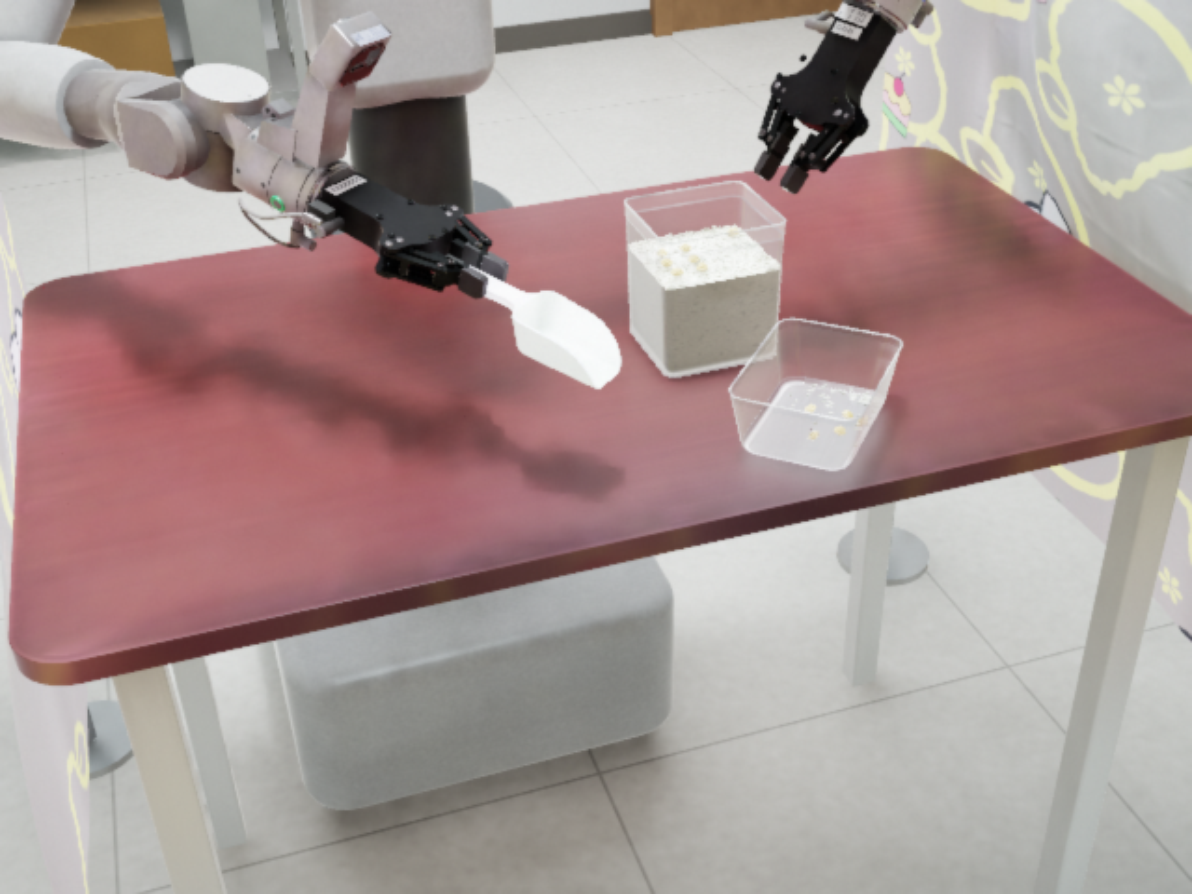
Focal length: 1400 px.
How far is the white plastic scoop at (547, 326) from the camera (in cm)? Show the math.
True span ≈ 10.9 cm
Opposite edges: (486, 296), (620, 363)
Span in the image = √((620 − 486)² + (363 − 296)²) = 150 px
Distance = focal length × true span ÷ span in the image = 1400 × 10.9 ÷ 150 = 101.7 cm
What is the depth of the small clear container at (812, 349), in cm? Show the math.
True span ≈ 11.4 cm
Opposite edges: (737, 375), (880, 407)
Span in the image = √((880 − 737)² + (407 − 375)²) = 147 px
Distance = focal length × true span ÷ span in the image = 1400 × 11.4 ÷ 147 = 108.6 cm
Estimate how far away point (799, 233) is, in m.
1.418
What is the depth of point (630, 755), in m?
1.833
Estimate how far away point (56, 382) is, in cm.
120.6
